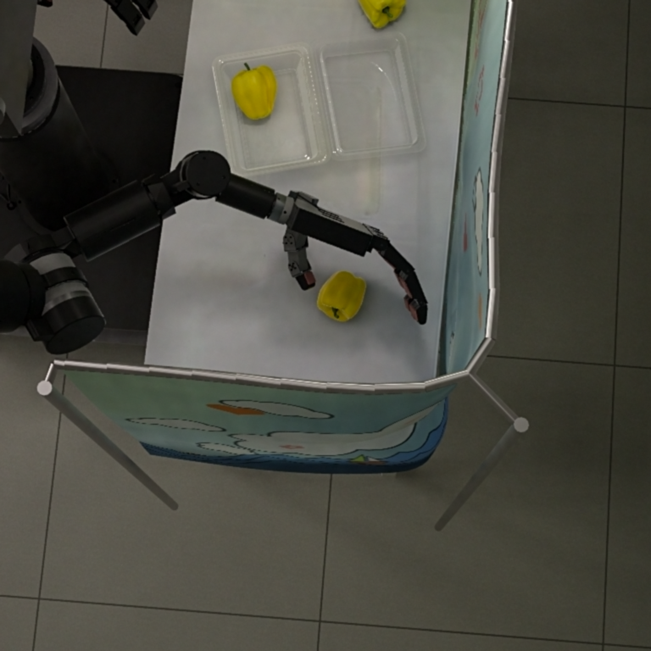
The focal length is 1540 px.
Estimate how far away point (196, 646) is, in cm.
326.6
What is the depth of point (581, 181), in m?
3.473
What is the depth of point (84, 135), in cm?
275.2
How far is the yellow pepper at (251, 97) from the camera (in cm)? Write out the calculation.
Real span: about 8.7 cm
Edges: (249, 117), (256, 67)
Span in the image = sqrt((256 - 249)^2 + (117 - 67)^2) = 50 px
Depth = focal length * real span / span in the image = 1540 * 8.7 / 50 = 268.0 cm
